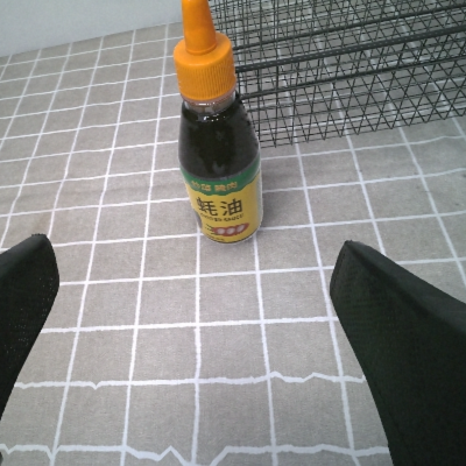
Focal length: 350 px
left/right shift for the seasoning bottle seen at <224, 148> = Right 1.6 cm.
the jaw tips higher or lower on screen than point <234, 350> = Higher.
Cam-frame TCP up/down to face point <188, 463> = Down.
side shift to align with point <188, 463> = Left 0.6 cm.
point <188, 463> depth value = 21.5 cm.
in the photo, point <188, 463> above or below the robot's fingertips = Below.
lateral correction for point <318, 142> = Right.
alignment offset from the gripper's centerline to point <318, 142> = Right 11.7 cm, then down 2.5 cm.
